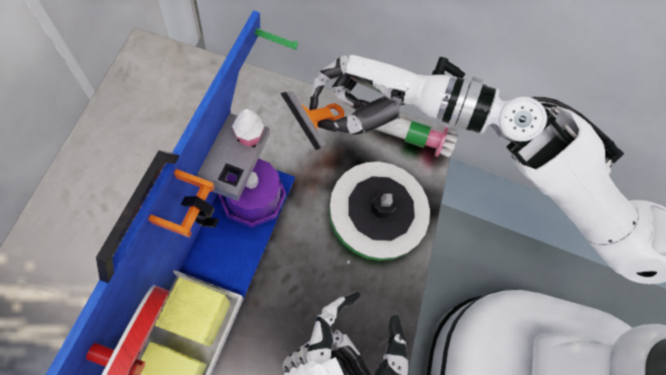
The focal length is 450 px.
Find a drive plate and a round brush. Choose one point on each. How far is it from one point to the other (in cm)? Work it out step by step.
Drive plate: at (373, 214), depth: about 61.1 cm
Round brush: at (443, 144), depth: about 65.0 cm
Difference across the image: about 14.5 cm
Depth difference = 65.0 - 61.1 = 3.9 cm
Distance = sqrt(difference across the image^2 + depth difference^2) = sqrt(14.5^2 + 3.9^2) = 15.0 cm
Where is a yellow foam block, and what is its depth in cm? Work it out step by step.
Position in the image: (195, 310)
Edge pixels: (183, 336), (203, 286)
Size in pixels = sqrt((203 - 183)^2 + (336 - 286)^2) = 54 px
Actual size: about 5.6 cm
Distance from the camera = focal length * actual size / size in pixels = 450 * 5.6 / 54 = 46.7 cm
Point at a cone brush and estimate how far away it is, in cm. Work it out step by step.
Position in the image: (247, 129)
Edge pixels: (235, 121), (261, 134)
Size in pixels = sqrt((261 - 235)^2 + (134 - 121)^2) = 29 px
Actual size: about 3.1 cm
Distance from the camera = focal length * actual size / size in pixels = 450 * 3.1 / 29 = 48.1 cm
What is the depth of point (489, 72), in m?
1.140
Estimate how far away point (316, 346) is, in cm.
39.3
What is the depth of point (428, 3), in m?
1.019
